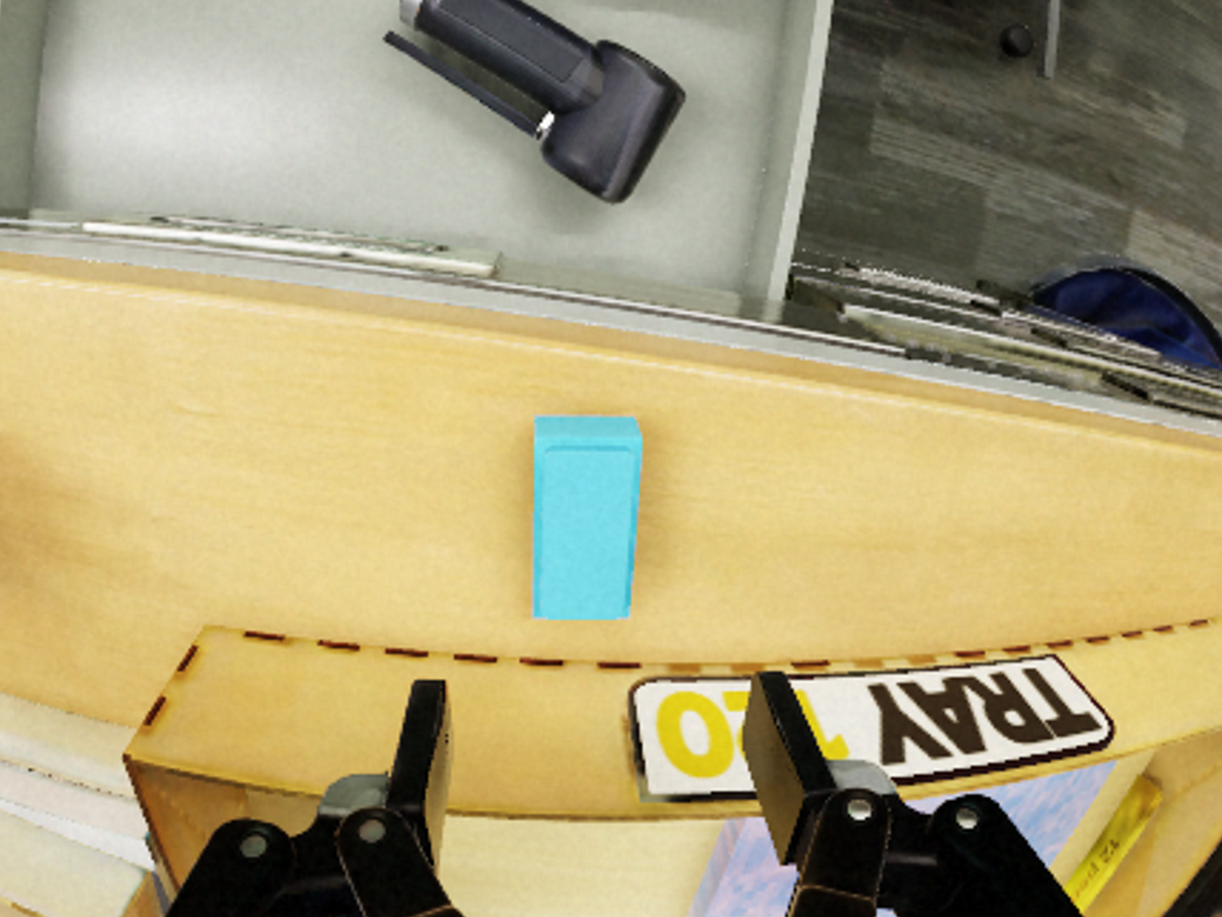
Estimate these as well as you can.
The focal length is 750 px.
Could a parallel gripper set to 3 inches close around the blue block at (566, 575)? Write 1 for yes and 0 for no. 1
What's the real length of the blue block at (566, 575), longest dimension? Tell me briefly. Looks like 2.5 inches.
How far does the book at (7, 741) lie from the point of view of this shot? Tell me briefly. 10.2 inches or so.
